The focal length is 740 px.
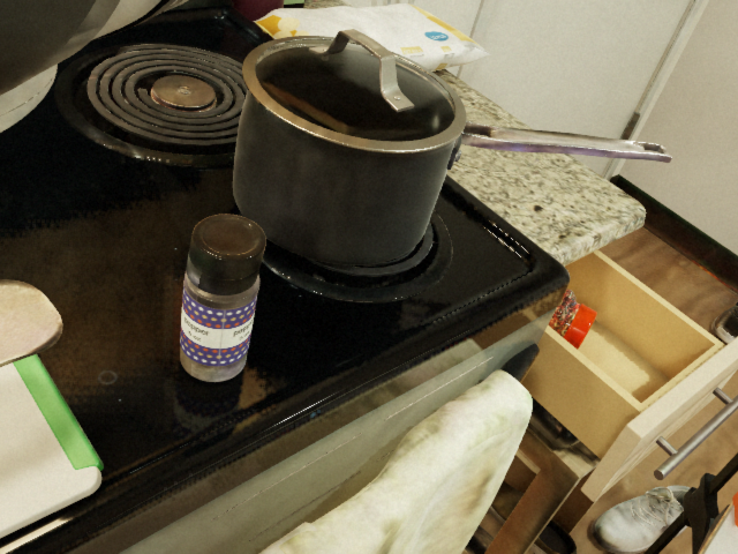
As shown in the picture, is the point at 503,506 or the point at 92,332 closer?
the point at 92,332

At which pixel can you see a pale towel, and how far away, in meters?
(471, 434), 0.585 meters

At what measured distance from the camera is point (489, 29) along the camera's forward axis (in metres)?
1.579

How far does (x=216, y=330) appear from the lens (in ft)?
1.499

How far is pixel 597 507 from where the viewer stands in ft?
5.318

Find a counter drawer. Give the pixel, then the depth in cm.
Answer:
[645,381], 85.1 cm

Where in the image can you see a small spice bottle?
(209,346)

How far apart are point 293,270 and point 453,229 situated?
0.173 m

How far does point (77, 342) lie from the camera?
0.492m

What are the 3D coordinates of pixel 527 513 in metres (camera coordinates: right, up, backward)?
(0.257, -0.382, -1.199)

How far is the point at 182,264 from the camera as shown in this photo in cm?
56.9

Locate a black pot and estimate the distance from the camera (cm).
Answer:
[284, 161], 53.7 cm

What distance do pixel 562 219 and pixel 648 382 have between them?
0.213 metres

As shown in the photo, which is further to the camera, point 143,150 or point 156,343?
point 143,150

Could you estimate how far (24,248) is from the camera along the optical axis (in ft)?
1.788

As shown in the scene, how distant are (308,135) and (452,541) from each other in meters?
0.388

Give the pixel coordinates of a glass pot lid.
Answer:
[382, 114]

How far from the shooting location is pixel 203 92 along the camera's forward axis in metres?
0.746

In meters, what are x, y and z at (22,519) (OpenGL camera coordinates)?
(-0.175, -0.123, -0.375)

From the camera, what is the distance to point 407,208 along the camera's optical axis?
0.564m

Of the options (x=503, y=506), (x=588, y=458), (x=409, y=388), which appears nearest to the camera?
(x=409, y=388)

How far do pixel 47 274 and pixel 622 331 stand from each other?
649 millimetres
